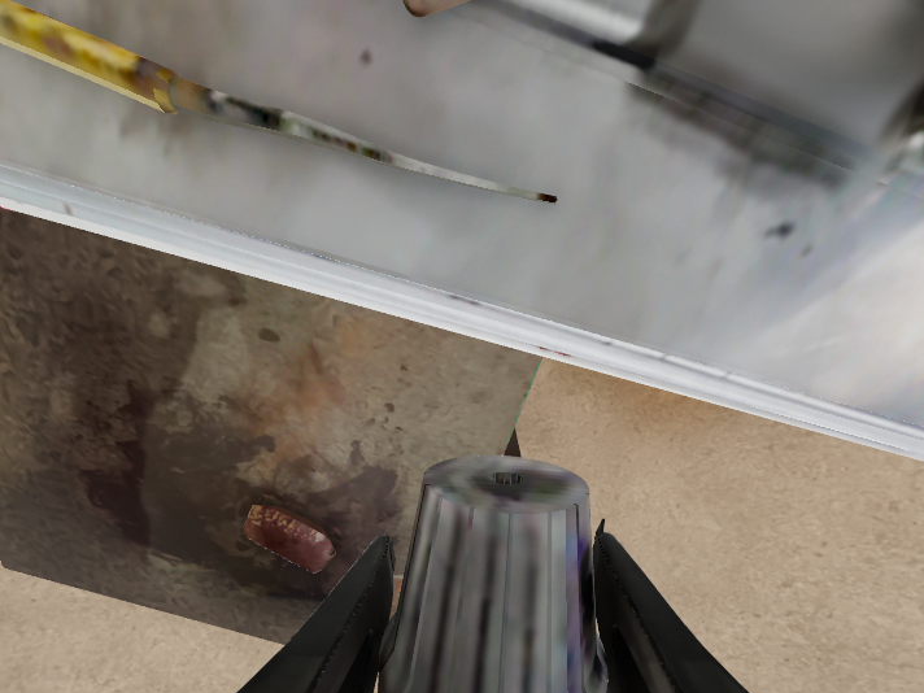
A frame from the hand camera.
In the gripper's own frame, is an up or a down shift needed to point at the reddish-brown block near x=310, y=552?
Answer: down
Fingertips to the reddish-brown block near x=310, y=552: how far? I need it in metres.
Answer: about 0.442 m
